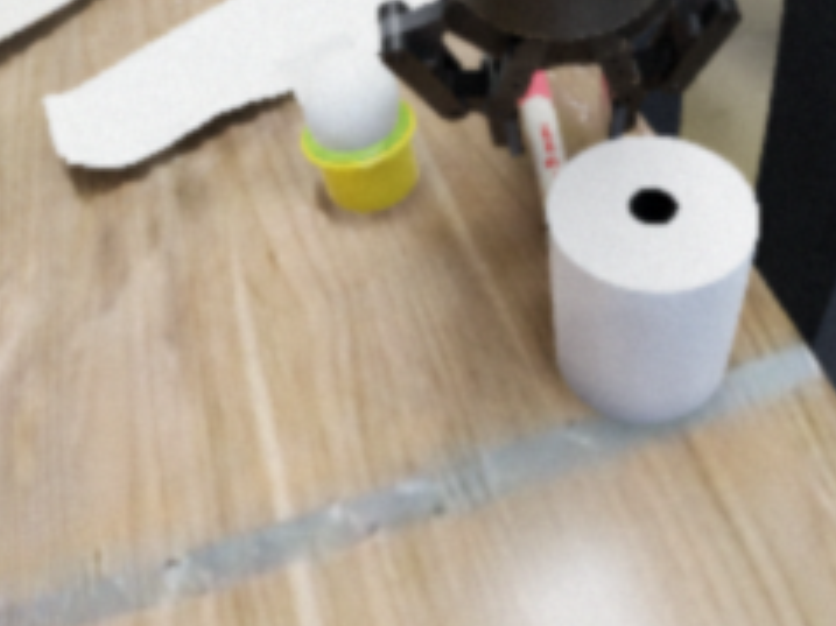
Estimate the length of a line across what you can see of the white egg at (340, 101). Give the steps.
Actual size: about 4.0 cm
Edges: (305, 101), (397, 101)
Size in the image = 397 - 305 = 92 px
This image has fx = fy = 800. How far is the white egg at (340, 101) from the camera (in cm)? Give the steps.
Distance = focal length * actual size / size in the image = 800 * 4.0 / 92 = 34.8 cm
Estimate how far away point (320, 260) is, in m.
0.37
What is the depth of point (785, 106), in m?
0.61
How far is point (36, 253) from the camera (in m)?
0.42
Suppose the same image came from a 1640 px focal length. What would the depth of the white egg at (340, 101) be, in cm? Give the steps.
Distance = focal length * actual size / size in the image = 1640 * 4.0 / 92 = 71.3 cm
